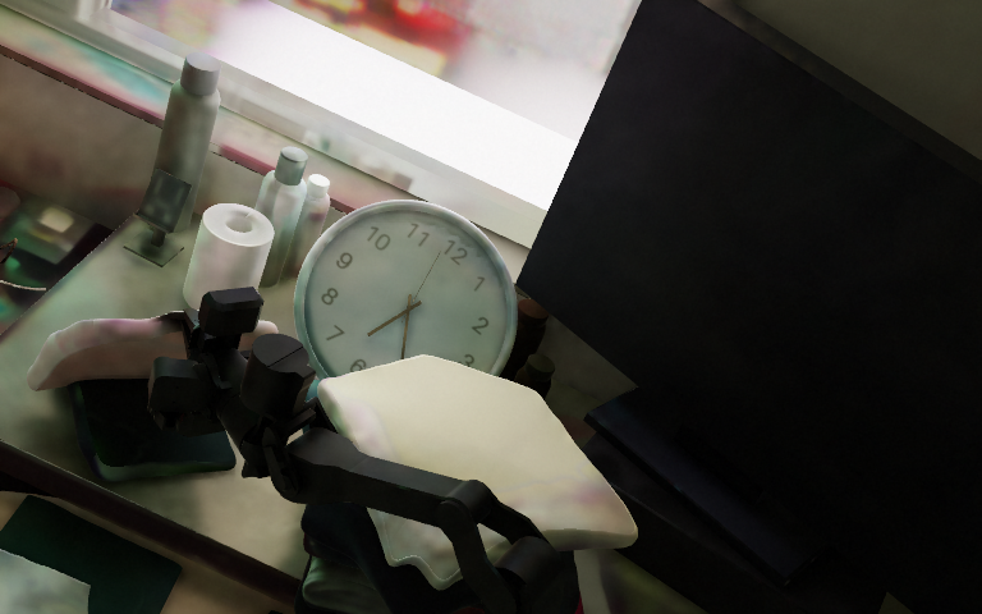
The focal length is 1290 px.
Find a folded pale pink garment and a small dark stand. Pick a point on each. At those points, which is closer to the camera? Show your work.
Folded pale pink garment: pixel (65, 363), depth ≈ 147.8 cm
Small dark stand: pixel (160, 189), depth ≈ 182.8 cm
Compare the depths: 147.8 < 182.8
Closer: folded pale pink garment
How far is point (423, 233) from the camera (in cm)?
179.6
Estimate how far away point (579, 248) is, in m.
1.756
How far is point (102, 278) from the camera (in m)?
1.789
